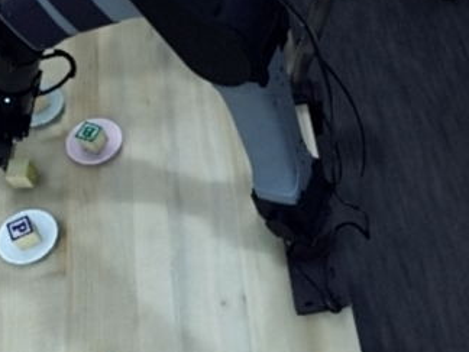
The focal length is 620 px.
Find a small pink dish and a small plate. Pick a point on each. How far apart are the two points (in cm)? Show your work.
Small pink dish: pixel (84, 154), depth ≈ 89.7 cm
Small plate: pixel (44, 222), depth ≈ 84.1 cm
Offset across the image ≈ 10.3 cm
Depth offset = 89.7 - 84.1 = 5.6 cm
Straight-line distance = √(offset across the image² + depth offset²) = √(10.3² + 5.6²) = 11.7 cm
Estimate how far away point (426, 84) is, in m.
2.040
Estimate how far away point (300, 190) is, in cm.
67.0
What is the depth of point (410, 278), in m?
1.709
